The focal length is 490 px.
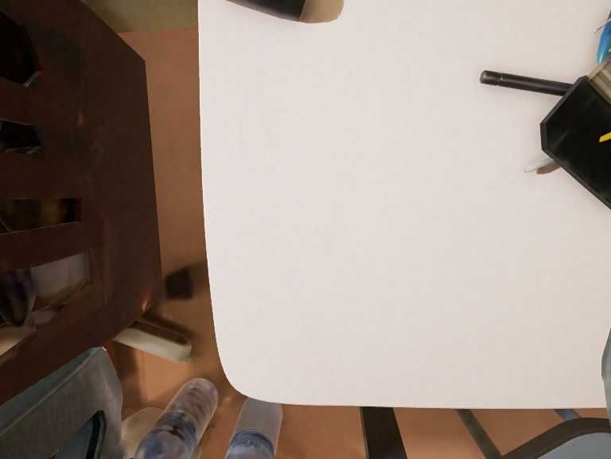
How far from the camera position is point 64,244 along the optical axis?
23.38 inches

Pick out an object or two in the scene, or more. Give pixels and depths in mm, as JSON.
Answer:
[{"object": "black precision screwdriver", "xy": [511, 80], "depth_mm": 365}, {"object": "water bottle", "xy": [178, 425], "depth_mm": 835}]

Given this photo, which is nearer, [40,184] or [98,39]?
[40,184]

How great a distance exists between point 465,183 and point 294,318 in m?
0.171

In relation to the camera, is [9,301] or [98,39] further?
[98,39]

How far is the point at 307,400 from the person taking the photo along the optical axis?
15.77 inches

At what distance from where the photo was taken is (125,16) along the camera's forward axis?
911 mm

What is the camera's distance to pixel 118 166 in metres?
0.802

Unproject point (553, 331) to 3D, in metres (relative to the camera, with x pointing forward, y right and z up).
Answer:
(0.387, 0.195, -0.080)

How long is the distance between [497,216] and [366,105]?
13.3 cm

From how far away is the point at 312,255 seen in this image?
0.393 metres

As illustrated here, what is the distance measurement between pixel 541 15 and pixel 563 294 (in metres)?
0.213

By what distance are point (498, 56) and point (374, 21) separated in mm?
98

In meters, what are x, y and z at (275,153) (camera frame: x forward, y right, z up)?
(0.389, -0.024, 0.060)

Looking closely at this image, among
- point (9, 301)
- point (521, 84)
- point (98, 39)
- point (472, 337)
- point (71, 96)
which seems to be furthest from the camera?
point (98, 39)

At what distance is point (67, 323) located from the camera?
589 millimetres

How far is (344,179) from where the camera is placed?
15.24 inches

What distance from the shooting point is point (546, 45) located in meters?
0.373
